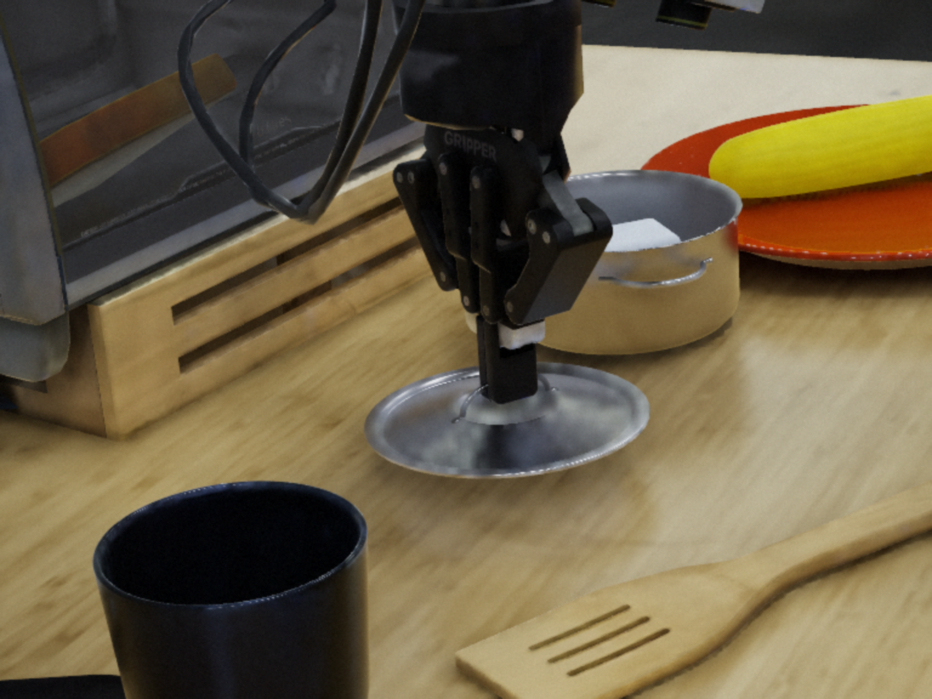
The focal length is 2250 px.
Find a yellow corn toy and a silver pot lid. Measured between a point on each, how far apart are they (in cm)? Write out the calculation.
Yellow corn toy: at (884, 135), depth: about 123.6 cm
Silver pot lid: at (528, 431), depth: about 93.2 cm
Offset across the image: about 25.3 cm
Depth offset = 123.6 - 93.2 = 30.4 cm
Straight-line distance = sqrt(offset across the image^2 + depth offset^2) = sqrt(25.3^2 + 30.4^2) = 39.6 cm
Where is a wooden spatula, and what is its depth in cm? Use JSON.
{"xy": [624, 640], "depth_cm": 80.9}
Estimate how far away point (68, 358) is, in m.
1.021
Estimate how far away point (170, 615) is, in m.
0.598
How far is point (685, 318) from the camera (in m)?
1.060
